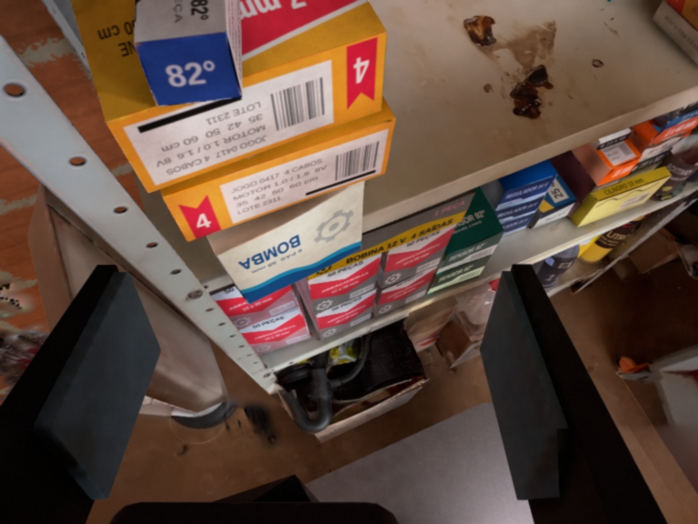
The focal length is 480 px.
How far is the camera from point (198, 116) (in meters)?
0.227

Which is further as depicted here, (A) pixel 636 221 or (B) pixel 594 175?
(A) pixel 636 221

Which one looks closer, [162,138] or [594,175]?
[162,138]

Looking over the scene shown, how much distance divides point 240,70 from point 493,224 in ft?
1.792

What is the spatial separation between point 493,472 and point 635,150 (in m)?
0.583

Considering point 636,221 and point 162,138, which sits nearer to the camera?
point 162,138

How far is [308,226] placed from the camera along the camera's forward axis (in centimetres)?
33.3

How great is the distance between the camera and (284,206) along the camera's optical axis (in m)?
0.313

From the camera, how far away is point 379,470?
33.52 inches

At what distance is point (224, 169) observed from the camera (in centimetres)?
26.5

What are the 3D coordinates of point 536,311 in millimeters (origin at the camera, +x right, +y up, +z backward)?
(38, -10, -97)

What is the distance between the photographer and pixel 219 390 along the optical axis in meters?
0.500

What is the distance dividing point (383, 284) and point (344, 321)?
0.387ft

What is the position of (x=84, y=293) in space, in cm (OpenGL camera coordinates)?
(-5.5, -0.7, -10.1)

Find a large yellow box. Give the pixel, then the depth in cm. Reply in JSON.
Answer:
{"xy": [320, 166], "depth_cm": 29.2}

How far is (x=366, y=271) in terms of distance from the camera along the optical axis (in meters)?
0.606

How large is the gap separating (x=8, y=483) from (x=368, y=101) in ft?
0.779

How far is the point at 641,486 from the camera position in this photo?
0.234ft
